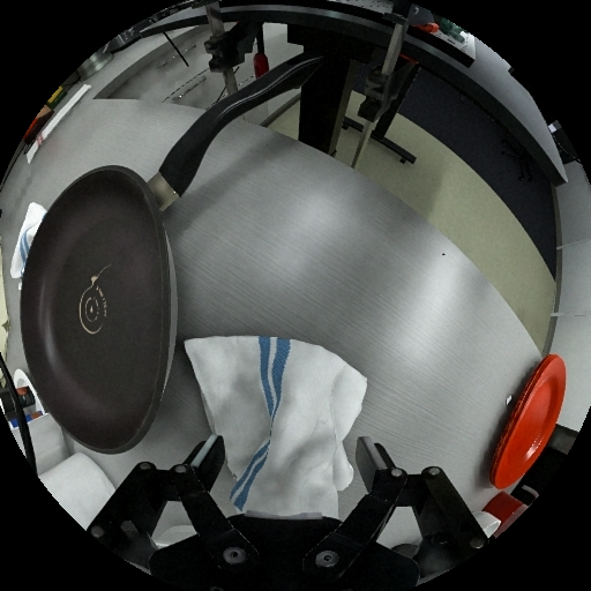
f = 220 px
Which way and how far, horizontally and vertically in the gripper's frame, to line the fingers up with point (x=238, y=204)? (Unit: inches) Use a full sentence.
To line the gripper up with point (x=238, y=204) in its own frame, it should move 2.0 inches left and 7.6 inches up.
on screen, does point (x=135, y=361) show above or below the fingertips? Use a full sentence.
Point (x=135, y=361) appears above the fingertips in the frame.
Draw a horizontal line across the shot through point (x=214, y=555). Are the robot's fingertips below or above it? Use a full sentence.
The robot's fingertips appear above point (x=214, y=555) in the shot.
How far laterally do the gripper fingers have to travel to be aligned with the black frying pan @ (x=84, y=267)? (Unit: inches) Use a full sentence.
The horizontal offset in the image from the tool tip to the black frying pan @ (x=84, y=267) is 10.4 inches left.
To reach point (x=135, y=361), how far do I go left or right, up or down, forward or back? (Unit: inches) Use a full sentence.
Relative to the gripper's fingertips, point (x=135, y=361) is positioned 6.4 inches left, 1.3 inches up and 1.9 inches forward.
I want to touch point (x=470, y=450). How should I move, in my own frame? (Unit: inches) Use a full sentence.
Measured from the fingertips in the gripper frame, point (x=470, y=450) lies 10.0 inches right, 4.7 inches down and 2.4 inches forward.
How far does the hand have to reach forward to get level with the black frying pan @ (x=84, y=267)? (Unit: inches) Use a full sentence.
The approach-axis offset between the TCP and the black frying pan @ (x=84, y=267) is 1.9 inches.
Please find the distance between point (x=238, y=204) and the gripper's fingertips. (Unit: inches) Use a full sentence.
From the fingertips, the distance to point (x=238, y=204) comes to 8.2 inches.
